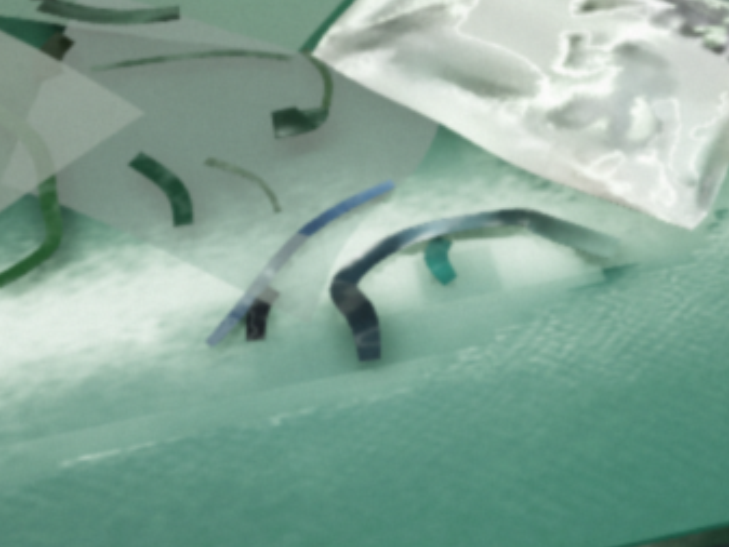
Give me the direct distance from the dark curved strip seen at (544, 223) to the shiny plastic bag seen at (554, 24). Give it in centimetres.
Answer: Roughly 8.1 centimeters.
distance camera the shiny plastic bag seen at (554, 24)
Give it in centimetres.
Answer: Roughly 28.7 centimeters.
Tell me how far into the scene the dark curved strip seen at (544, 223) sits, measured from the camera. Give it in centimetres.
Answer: Roughly 25.2 centimeters.
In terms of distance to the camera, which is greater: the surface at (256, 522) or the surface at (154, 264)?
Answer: The surface at (154, 264).
